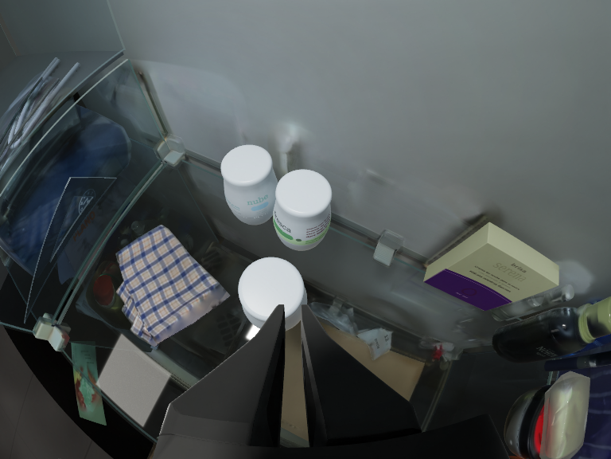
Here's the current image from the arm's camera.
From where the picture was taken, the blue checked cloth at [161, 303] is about 24 cm away.
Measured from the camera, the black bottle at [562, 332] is 15 cm away.
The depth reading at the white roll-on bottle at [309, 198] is 21 cm.
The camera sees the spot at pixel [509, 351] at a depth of 21 cm.
